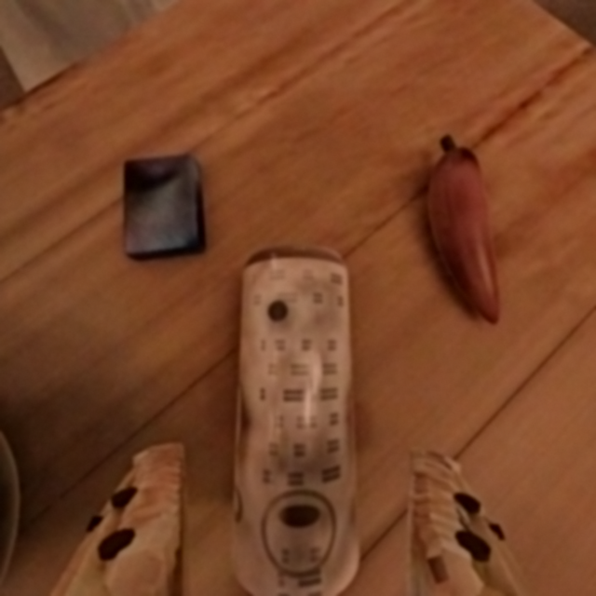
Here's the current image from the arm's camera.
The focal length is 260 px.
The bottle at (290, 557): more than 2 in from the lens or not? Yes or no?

yes

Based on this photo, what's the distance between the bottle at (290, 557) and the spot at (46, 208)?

11.4 in

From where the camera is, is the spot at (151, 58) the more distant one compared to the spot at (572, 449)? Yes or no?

yes

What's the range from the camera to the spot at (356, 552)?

4.7 in

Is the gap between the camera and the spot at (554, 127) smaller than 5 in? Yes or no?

no

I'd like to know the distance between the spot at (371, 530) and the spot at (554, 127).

14.0 in

